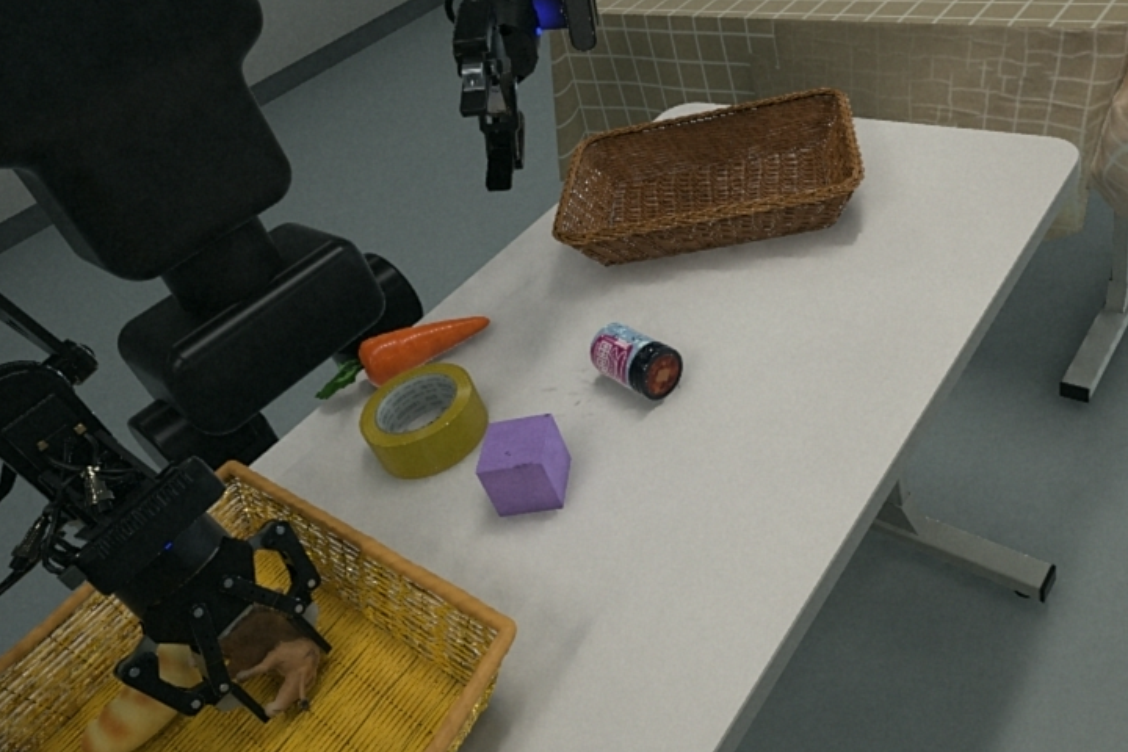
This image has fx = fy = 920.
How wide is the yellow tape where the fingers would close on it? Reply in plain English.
The span of the yellow tape from edge to edge is 10.7 cm.

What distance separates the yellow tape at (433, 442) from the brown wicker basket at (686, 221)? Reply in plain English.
The straight-line distance between the yellow tape at (433, 442) and the brown wicker basket at (686, 221) is 34.5 cm.

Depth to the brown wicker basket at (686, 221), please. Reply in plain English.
The camera sees the brown wicker basket at (686, 221) at a depth of 97.8 cm.

